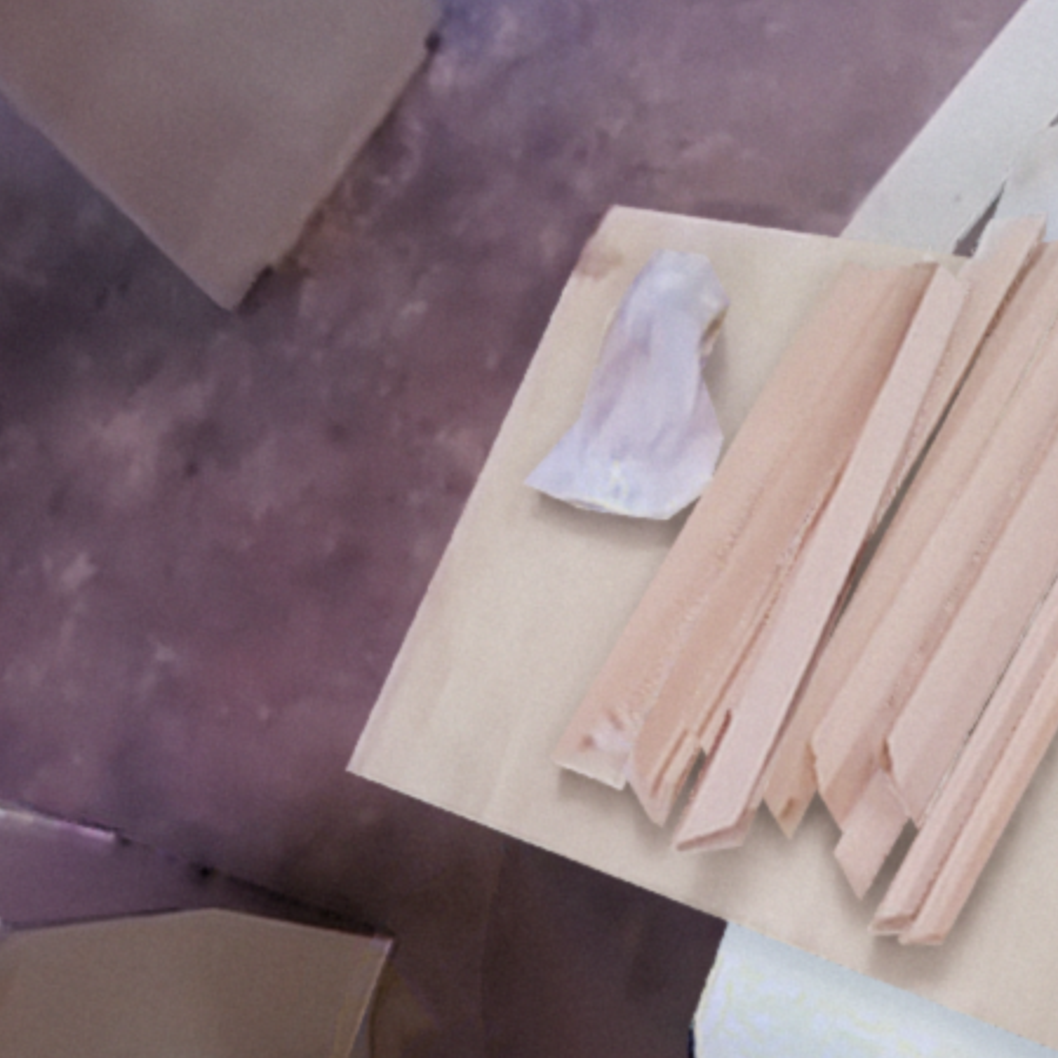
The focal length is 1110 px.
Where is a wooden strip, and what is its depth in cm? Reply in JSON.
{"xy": [741, 751], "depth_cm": 43.9}
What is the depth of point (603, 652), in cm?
51.0
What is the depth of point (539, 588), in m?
0.532
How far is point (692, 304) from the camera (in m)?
0.532
